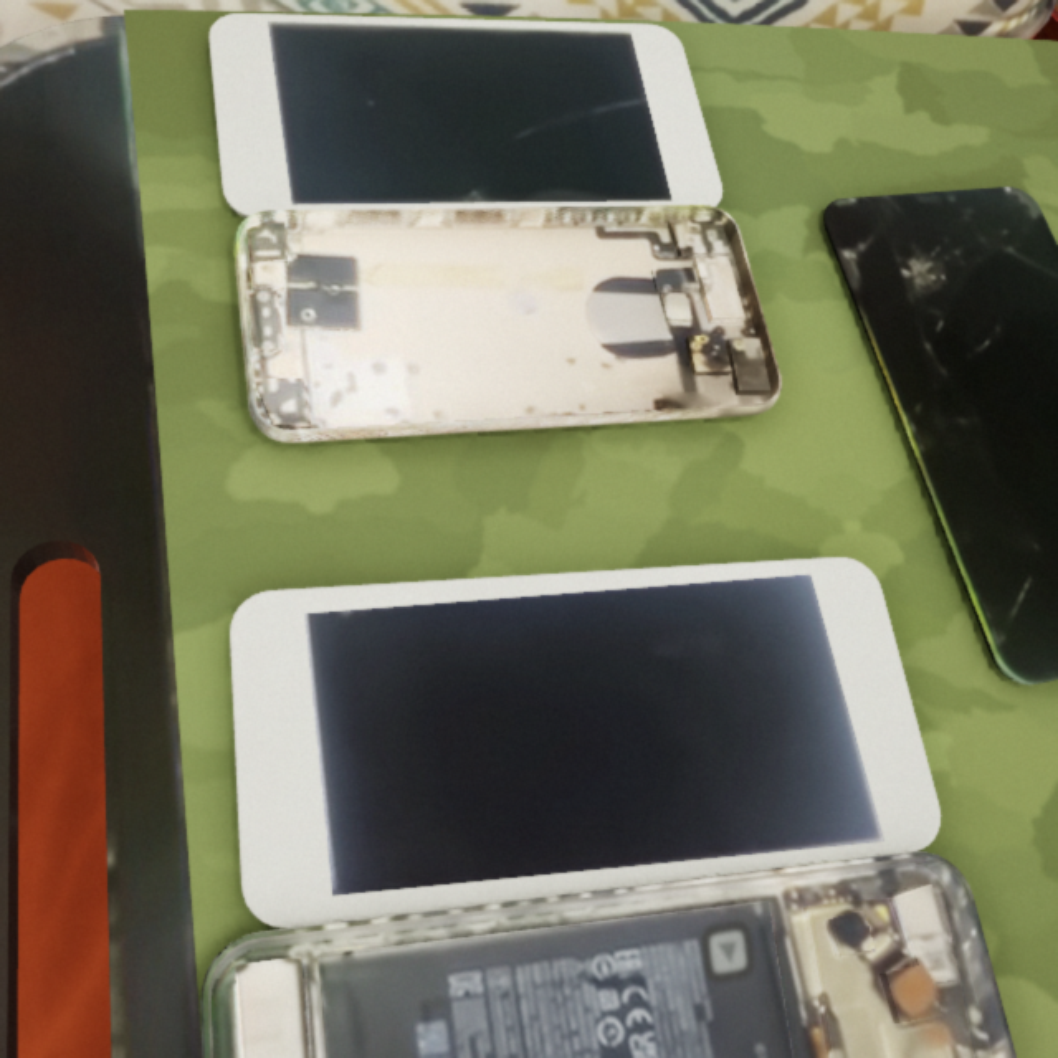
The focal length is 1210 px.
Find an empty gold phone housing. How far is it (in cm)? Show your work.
Location: (670, 319)
Edges: (241, 329), (758, 298)
Span in pixels = sqrt((758 - 241)^2 + (329 - 298)^2) = 518 px
True span: about 14.0 cm
Distance = focal length * true span / span in pixels = 1210 * 14.0 / 518 = 32.7 cm
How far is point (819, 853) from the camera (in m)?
0.273
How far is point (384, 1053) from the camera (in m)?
0.234
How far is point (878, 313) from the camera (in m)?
0.341
